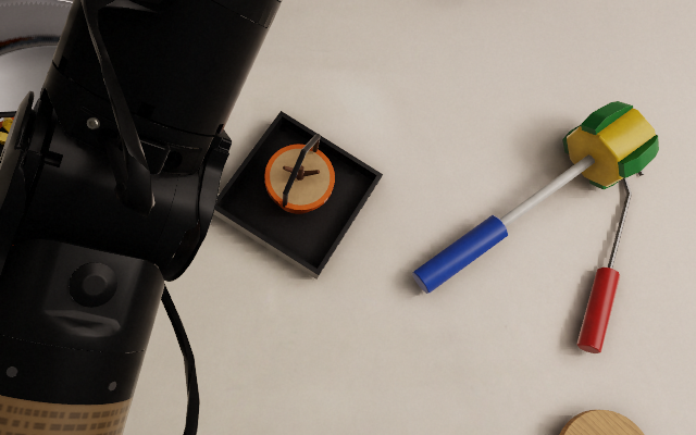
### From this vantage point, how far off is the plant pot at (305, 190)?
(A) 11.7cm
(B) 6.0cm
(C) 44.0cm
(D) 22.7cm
C

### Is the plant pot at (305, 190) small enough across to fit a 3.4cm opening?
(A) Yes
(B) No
B

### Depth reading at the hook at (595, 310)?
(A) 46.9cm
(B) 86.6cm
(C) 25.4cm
A

